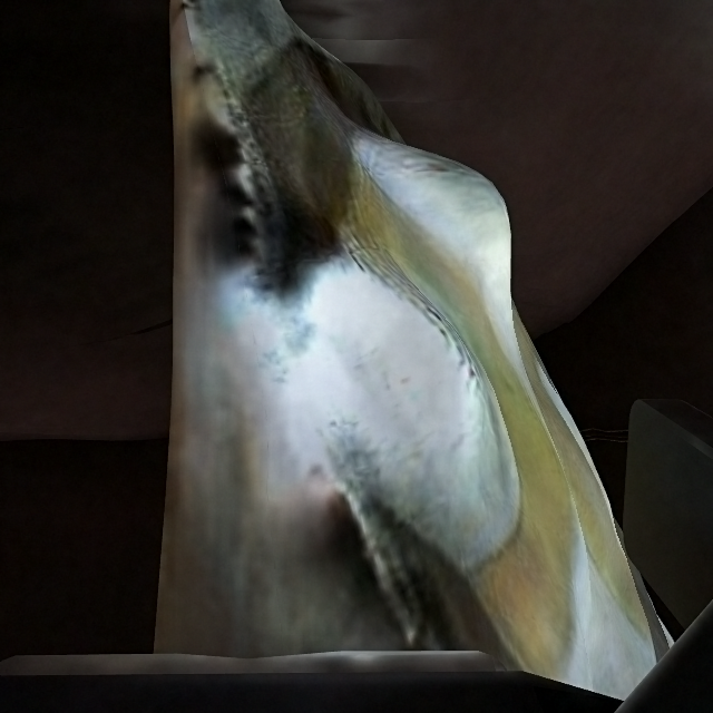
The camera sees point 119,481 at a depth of 386 millimetres.
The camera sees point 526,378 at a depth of 152 millimetres.
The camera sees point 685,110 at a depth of 310 millimetres.
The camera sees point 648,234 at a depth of 406 millimetres.
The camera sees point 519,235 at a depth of 333 millimetres.
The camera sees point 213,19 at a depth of 122 millimetres.
